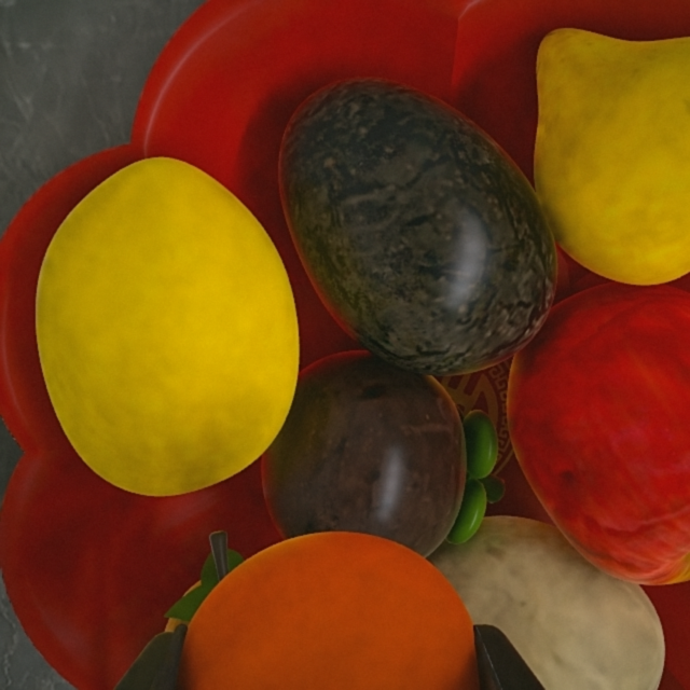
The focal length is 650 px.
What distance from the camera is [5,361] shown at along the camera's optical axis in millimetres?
173

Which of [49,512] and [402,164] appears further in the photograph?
[49,512]

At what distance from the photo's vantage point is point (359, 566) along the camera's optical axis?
0.087 metres

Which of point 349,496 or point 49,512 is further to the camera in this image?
point 49,512

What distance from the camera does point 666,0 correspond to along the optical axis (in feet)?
0.499

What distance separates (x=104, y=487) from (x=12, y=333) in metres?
0.054

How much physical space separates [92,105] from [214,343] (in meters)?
0.121

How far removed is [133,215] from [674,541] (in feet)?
0.441

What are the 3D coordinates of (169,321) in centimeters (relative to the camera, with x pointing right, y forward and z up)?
(-3.5, 13.0, 0.5)

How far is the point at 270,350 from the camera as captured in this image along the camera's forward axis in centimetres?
14.5

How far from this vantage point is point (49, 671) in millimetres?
243

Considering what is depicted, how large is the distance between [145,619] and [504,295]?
146 mm

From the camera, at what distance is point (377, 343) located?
0.160 metres

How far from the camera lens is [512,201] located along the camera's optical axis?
0.147 m

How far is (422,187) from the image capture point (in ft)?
0.463

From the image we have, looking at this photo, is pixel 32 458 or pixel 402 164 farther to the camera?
pixel 32 458

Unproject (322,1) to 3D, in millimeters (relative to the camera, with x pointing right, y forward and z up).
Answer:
(-5, 158, 83)
